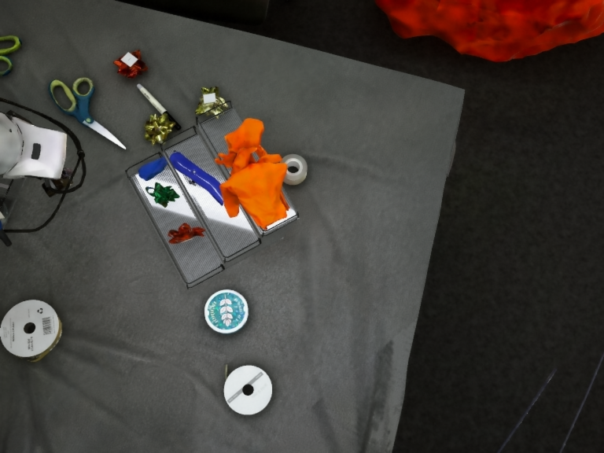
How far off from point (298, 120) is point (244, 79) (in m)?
0.142

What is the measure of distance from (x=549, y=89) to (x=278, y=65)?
3.995ft

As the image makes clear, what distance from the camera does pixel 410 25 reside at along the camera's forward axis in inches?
78.95

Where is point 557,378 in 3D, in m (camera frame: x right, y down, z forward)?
(0.738, 0.439, 1.888)

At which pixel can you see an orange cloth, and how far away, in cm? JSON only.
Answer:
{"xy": [259, 186], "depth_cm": 111.7}

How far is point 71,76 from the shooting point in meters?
1.316

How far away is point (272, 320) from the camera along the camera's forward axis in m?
1.181

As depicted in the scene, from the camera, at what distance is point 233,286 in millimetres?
1198

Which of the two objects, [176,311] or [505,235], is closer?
[176,311]

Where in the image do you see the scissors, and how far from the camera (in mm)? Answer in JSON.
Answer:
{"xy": [82, 112], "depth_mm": 1281}

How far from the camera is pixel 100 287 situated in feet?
3.893

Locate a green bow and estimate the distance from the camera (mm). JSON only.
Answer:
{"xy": [160, 196], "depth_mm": 1176}

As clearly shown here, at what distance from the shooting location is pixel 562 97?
217.7cm

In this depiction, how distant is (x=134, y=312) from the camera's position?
1175 mm

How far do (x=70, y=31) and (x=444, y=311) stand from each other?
4.120 feet

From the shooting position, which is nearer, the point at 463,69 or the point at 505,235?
the point at 505,235

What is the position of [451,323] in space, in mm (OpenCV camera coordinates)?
(438, 285, 1924)

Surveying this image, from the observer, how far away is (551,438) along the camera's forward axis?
1835 millimetres

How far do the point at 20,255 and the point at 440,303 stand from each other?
1.202m

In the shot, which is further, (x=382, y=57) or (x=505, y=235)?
(x=382, y=57)
